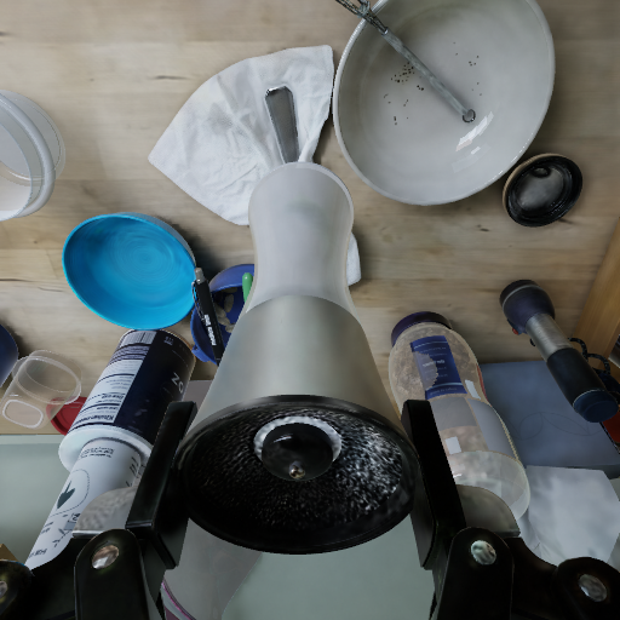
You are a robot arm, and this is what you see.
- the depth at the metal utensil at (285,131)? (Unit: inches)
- Looks like 13.5 inches.
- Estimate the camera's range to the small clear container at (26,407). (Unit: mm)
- That's 447 millimetres.
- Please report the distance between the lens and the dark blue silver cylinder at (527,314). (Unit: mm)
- The depth is 395 millimetres.
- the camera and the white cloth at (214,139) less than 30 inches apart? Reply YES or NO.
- YES
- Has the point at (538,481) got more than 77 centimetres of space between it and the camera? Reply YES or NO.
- NO
